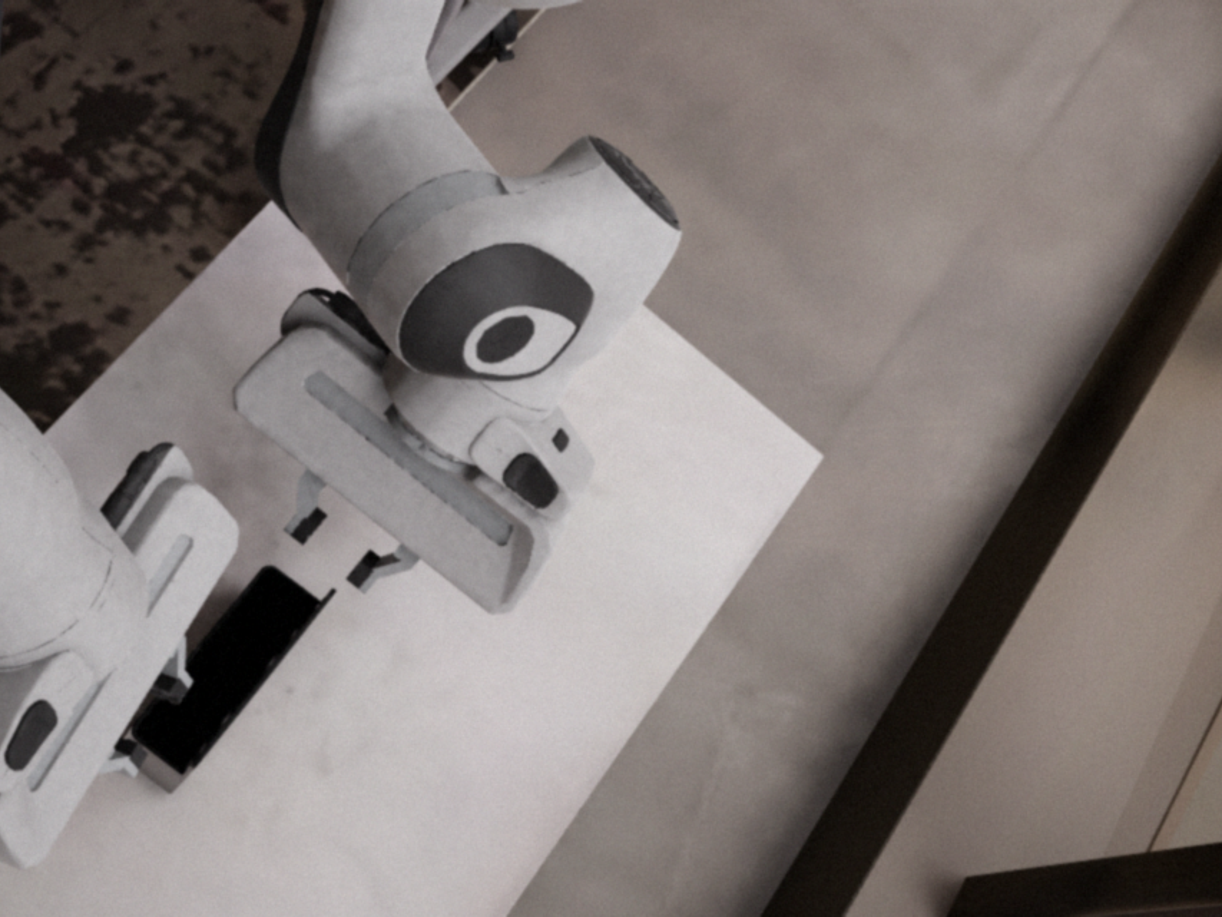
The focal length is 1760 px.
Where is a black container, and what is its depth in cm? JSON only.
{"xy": [271, 595], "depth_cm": 103.6}
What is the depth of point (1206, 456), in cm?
227.4
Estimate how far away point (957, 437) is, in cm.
222.5
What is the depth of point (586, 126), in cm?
214.8
